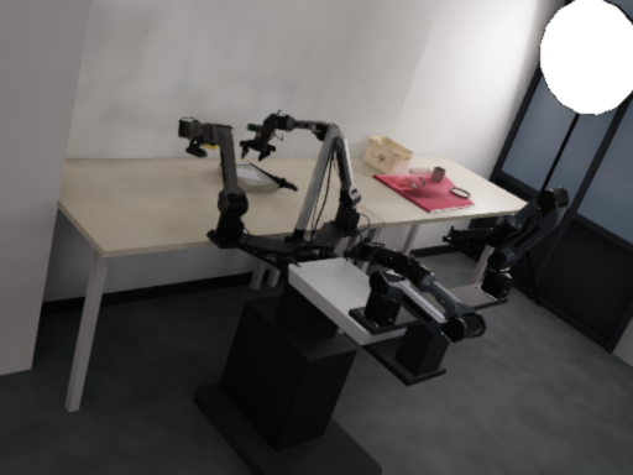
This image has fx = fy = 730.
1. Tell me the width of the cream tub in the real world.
Somewhere near 0.25 m.
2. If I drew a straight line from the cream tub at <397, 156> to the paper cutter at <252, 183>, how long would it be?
I'd say 1.02 m.
